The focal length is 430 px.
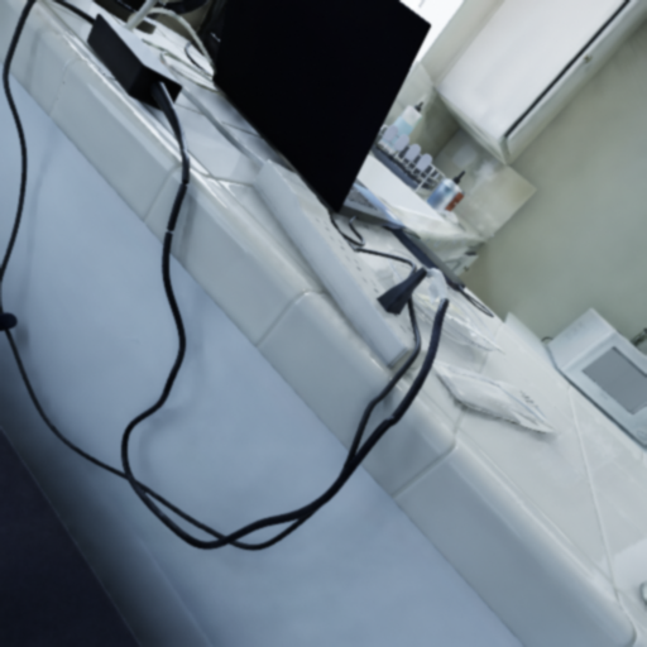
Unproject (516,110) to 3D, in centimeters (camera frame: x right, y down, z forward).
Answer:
(80.3, -88.8, 180.5)

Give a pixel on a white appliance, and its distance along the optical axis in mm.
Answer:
(617, 382), 1974 mm

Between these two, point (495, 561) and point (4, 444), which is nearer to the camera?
point (495, 561)

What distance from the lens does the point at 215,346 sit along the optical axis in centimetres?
39.1

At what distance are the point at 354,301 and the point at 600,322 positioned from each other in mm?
2154

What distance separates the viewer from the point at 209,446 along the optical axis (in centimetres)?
41.3

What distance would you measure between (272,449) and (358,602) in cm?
14.5

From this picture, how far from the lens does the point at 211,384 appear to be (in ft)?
1.312

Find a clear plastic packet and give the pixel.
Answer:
[479, 387]

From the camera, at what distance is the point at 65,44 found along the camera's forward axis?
39.7 centimetres

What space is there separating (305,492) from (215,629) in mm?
212

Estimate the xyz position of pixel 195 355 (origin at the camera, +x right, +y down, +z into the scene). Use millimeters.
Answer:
(-120, 30, 404)

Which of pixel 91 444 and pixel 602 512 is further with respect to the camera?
pixel 91 444

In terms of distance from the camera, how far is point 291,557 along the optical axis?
0.389 meters

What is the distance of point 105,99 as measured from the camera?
378 mm

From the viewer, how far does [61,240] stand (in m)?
0.464

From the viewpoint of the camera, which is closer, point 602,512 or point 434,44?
point 602,512

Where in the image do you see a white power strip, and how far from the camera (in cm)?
[350, 282], 35.8 cm

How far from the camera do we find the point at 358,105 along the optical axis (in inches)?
19.61

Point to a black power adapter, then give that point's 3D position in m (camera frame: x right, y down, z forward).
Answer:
(129, 66), at (-0.180, -0.239, 0.402)

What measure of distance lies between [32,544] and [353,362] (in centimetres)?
31.3
